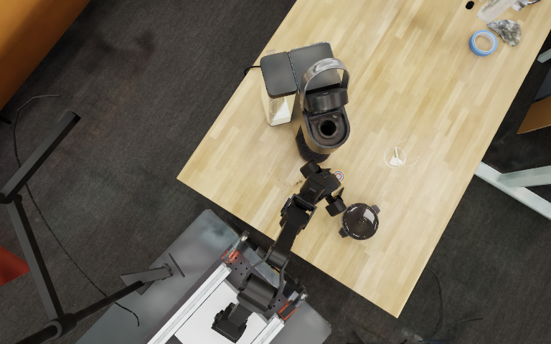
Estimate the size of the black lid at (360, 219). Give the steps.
Actual size ≈ 12.2 cm
Edge pixels: (360, 202), (360, 240)
Apparent size = 240 − 202 = 38 px
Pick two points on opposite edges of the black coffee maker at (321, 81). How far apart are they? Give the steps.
Actual size ≈ 26.6 cm
Edge pixels: (305, 141), (331, 47)
Apparent size = √((331 − 305)² + (141 − 47)²) = 98 px
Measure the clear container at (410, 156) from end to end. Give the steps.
Actual size ≈ 12.2 cm
Edge pixels: (383, 158), (418, 149)
Apparent size = √((418 − 383)² + (158 − 149)²) = 36 px
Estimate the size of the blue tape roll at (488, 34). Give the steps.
Actual size ≈ 10.4 cm
Edge pixels: (473, 53), (492, 33)
Apparent size = √((492 − 473)² + (53 − 33)²) = 28 px
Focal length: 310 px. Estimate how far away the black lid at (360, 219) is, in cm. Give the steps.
Distance = focal length × actual size / apparent size = 310 × 12.2 / 38 = 99.5 cm
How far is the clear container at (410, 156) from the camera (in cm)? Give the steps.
Distance = focal length × actual size / apparent size = 310 × 12.2 / 36 = 105.1 cm
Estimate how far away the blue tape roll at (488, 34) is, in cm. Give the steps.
Distance = focal length × actual size / apparent size = 310 × 10.4 / 28 = 115.1 cm
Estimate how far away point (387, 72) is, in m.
1.17
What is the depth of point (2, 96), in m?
1.63
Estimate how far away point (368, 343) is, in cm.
169.8
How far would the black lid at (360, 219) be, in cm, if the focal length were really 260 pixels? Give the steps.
Distance = focal length × actual size / apparent size = 260 × 12.2 / 38 = 83.5 cm
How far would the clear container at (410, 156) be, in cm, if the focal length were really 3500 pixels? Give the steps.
Distance = focal length × actual size / apparent size = 3500 × 12.2 / 36 = 1186.1 cm
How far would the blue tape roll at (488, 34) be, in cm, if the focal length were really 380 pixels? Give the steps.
Distance = focal length × actual size / apparent size = 380 × 10.4 / 28 = 141.1 cm
